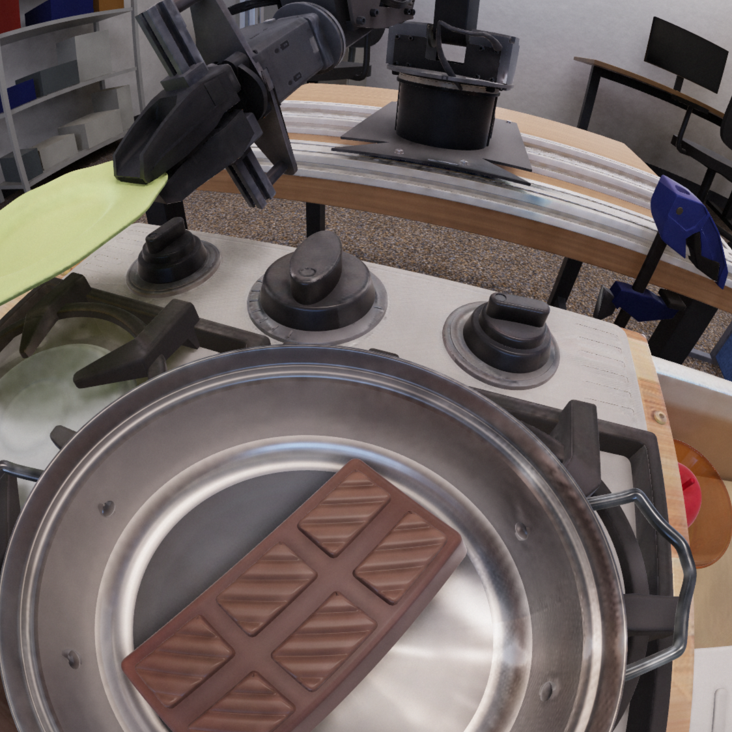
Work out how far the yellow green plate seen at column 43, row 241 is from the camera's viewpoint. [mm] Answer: 100
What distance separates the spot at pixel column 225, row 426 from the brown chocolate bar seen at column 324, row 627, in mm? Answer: 47
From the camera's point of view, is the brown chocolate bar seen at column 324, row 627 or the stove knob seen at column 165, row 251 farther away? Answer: stove knob
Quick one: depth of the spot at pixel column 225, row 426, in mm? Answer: 86
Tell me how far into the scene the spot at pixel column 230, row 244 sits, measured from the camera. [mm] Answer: 200
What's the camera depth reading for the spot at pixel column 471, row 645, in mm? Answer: 68
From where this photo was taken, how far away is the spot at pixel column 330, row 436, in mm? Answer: 95
